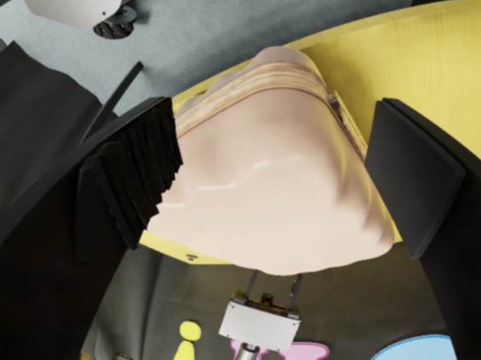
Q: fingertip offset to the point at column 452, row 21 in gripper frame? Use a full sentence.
To touch the point at column 452, row 21, the robot must shift its gripper 18.4 cm right, 7.5 cm up and 13.8 cm forward.
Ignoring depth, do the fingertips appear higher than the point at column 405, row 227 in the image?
Yes.
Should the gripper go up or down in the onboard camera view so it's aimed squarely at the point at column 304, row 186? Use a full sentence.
In the wrist camera image, pointing straight at the point at column 304, row 186 requires the gripper to move down.
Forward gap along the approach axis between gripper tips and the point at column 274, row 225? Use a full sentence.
The forward offset of the point at column 274, row 225 from the gripper's fingertips along the tool axis is 5.8 cm.
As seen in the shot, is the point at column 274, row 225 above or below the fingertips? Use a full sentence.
In the shot, the point at column 274, row 225 is below the fingertips.
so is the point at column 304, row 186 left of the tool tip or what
No.
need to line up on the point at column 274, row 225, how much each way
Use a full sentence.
You point straight at the point at column 274, row 225 after moving 0.2 cm right and 10.9 cm down.
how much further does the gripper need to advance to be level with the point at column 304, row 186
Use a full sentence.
The point at column 304, row 186 lies ahead of the gripper tips, along the gripper axis, by 3.8 cm.
